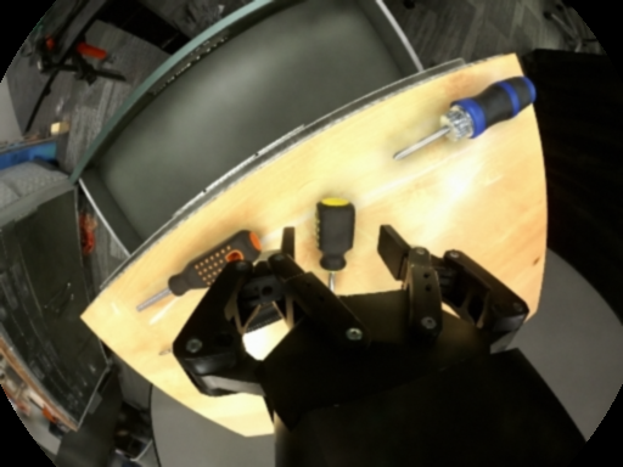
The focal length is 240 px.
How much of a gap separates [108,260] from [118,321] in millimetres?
1378

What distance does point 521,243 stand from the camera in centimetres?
23.5

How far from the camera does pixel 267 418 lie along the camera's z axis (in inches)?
14.34

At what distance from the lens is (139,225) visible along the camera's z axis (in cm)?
40.9

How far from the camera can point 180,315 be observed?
24.3 cm

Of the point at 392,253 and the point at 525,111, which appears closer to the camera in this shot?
the point at 392,253

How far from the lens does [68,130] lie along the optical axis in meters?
0.794

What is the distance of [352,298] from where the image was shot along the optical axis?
90mm

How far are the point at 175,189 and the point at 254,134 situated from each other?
0.588 feet

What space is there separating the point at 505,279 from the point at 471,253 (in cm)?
10.3

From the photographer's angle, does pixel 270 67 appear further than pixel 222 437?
No

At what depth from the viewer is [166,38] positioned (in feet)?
1.287

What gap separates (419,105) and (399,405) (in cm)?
21.0

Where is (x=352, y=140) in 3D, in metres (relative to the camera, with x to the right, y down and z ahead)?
(0.033, -0.075, 0.180)

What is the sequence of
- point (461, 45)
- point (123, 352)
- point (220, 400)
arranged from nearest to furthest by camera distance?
1. point (123, 352)
2. point (220, 400)
3. point (461, 45)

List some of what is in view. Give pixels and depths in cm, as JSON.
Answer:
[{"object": "orange black dotted screwdriver", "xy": [248, 249], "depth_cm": 18.2}]

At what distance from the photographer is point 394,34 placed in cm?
25.8

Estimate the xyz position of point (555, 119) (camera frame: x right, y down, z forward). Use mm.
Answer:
(1323, -617, 690)
